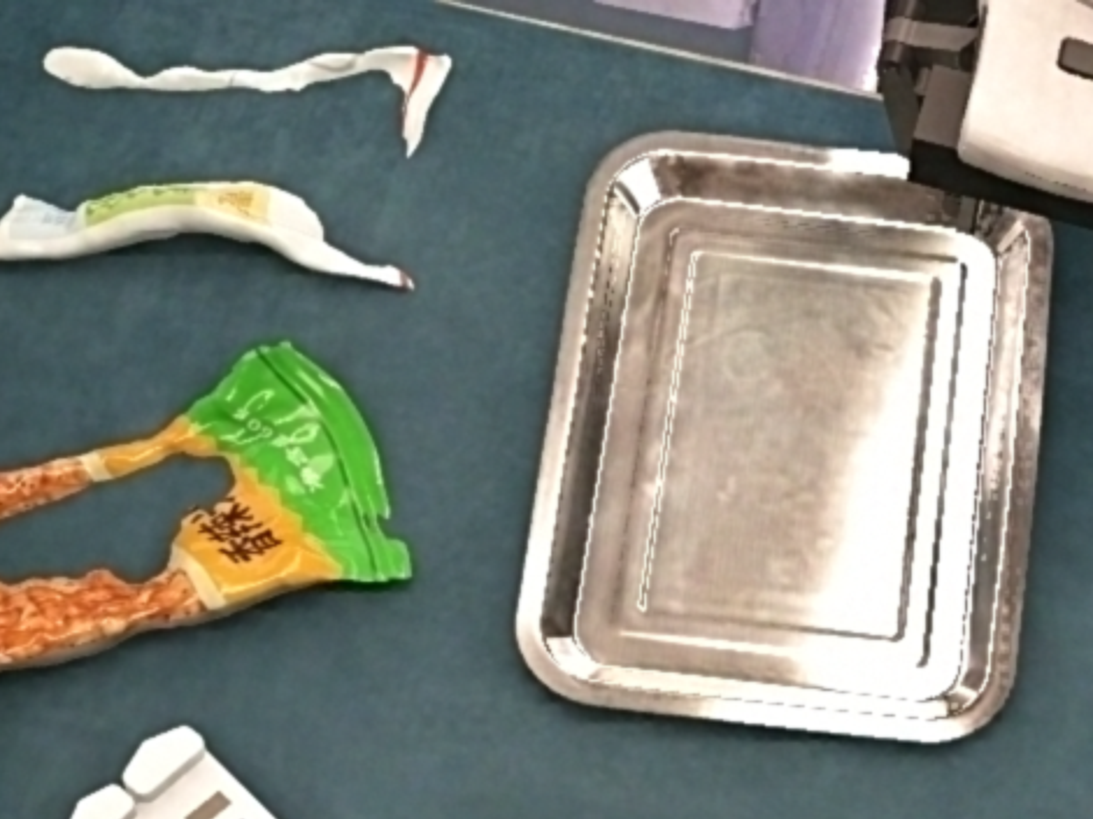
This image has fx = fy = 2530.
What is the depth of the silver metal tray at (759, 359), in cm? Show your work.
Real size ≈ 18.5 cm
Opposite edges: (549, 408), (1036, 462)
Size in pixels = √((1036 − 549)² + (462 − 408)²) = 490 px
Distance from the camera = focal length × real size / size in pixels = 2530 × 18.5 / 490 = 95.5 cm
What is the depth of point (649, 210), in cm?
100.5
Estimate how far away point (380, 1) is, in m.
1.042
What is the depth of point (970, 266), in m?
1.002
